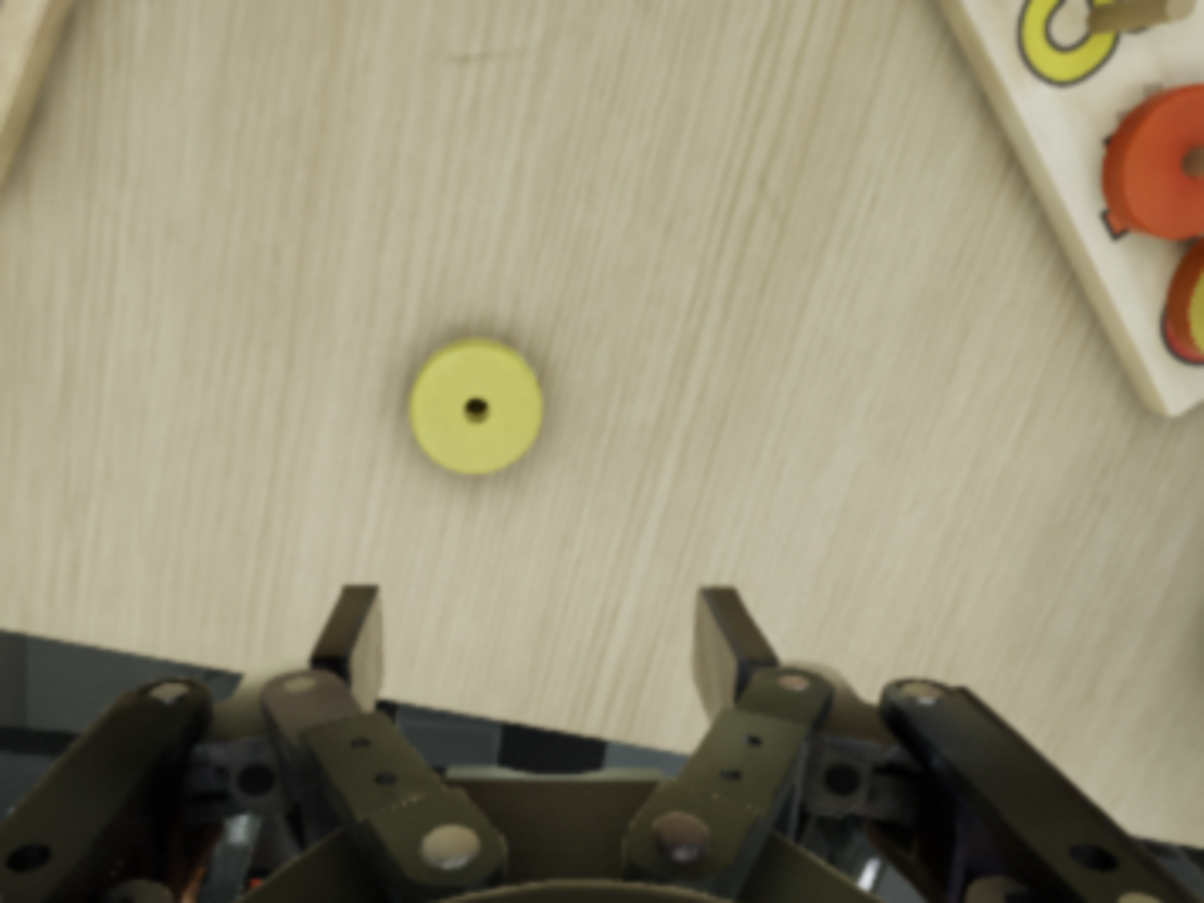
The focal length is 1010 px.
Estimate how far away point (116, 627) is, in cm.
30.8
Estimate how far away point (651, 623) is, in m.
0.317
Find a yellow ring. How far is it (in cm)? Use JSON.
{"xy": [512, 400], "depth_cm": 27.8}
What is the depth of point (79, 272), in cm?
27.1
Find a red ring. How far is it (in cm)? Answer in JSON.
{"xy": [1178, 197], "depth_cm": 25.5}
